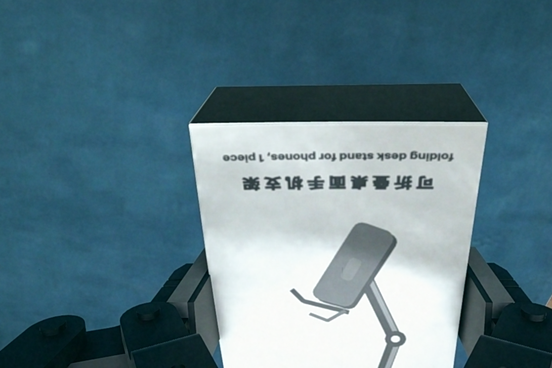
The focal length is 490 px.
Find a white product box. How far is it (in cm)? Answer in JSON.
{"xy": [294, 212], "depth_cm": 12.2}
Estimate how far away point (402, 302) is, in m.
0.132
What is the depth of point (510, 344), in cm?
8.7
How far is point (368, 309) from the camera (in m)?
0.134
